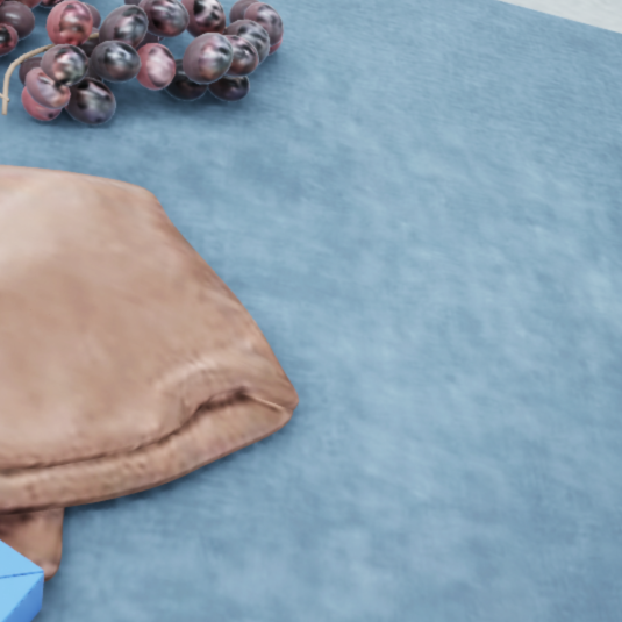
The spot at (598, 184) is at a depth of 479 millimeters.
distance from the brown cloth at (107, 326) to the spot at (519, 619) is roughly 170 millimeters
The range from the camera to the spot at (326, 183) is 422 millimeters.
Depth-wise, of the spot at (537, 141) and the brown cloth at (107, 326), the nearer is the brown cloth at (107, 326).
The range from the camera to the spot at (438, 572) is 302 millimeters.
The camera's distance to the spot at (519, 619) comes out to 298 millimeters.
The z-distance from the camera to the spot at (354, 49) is 502 millimeters.
